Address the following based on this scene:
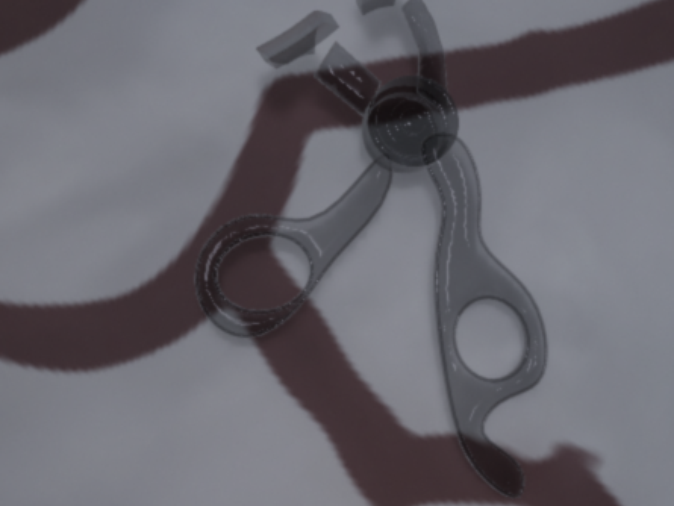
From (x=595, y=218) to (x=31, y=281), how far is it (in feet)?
0.373

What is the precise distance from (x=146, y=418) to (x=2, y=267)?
4.3cm

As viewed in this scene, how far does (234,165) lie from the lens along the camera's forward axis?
212mm

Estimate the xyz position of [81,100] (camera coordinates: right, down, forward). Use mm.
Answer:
(-53, -31, 216)

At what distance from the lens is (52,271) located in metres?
0.212

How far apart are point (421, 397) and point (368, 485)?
2.0 centimetres

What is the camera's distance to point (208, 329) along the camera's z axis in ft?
0.683

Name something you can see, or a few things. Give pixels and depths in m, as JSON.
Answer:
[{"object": "clear grey eyelash curler", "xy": [423, 137], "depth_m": 0.193}]

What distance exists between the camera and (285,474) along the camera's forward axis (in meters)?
0.203

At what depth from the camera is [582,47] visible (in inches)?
8.27

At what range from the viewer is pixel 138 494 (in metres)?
0.206

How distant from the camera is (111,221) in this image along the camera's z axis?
0.213 metres

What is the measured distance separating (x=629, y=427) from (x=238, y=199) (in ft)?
0.289

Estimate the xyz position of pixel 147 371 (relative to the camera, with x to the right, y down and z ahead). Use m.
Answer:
(-0.038, 0.024, 0.209)

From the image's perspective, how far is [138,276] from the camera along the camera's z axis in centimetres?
21.1
